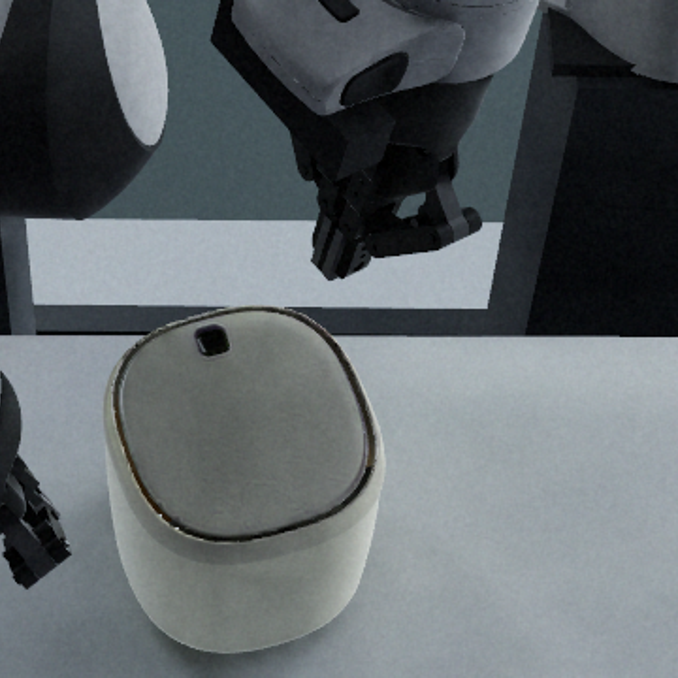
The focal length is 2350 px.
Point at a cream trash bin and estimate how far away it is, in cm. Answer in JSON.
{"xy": [200, 484], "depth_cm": 112.2}
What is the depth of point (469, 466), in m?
1.276
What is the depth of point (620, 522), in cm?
125.4
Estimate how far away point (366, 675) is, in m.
1.209
